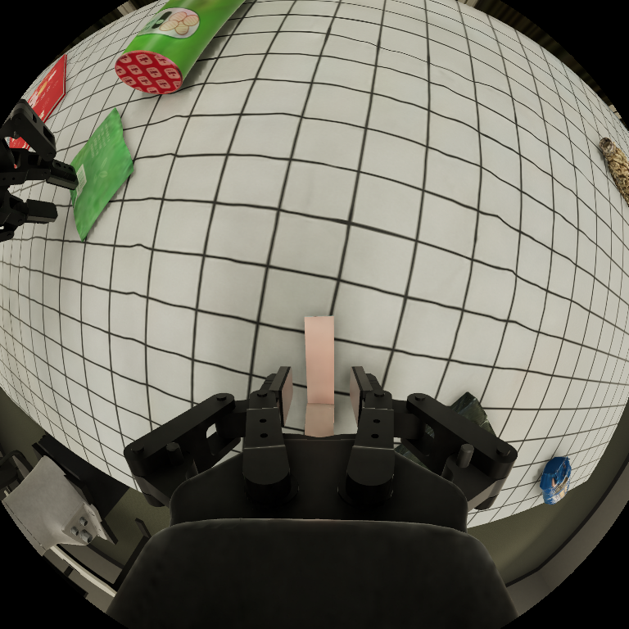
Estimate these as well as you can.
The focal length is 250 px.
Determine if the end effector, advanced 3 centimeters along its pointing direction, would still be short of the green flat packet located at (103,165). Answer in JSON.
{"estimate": false}
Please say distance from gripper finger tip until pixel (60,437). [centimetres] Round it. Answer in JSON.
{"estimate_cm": 41}
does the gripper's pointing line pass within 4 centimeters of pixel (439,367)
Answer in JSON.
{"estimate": false}
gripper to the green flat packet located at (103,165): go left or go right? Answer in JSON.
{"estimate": "left"}
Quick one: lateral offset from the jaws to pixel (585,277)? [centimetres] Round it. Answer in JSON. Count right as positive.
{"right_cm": 27}
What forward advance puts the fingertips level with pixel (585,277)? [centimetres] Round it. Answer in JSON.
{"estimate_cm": 2}
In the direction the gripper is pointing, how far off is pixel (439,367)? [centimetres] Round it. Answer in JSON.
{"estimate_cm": 2}
